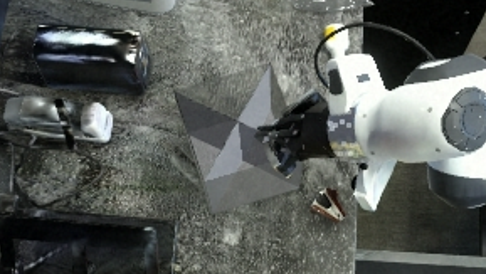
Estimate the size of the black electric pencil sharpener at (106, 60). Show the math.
Physical size ≈ 18.6 cm
Opposite edges: (32, 54), (151, 64)
Size in pixels = sqrt((151 - 32)^2 + (64 - 54)^2) = 119 px
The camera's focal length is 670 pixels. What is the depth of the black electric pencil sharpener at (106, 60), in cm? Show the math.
Depth = focal length * physical size / size in pixels = 670 * 18.6 / 119 = 104.7 cm
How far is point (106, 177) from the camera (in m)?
1.088
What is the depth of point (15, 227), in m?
0.932
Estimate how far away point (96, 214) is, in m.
1.049
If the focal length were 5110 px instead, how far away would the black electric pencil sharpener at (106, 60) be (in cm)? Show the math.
Depth = focal length * physical size / size in pixels = 5110 * 18.6 / 119 = 798.7 cm
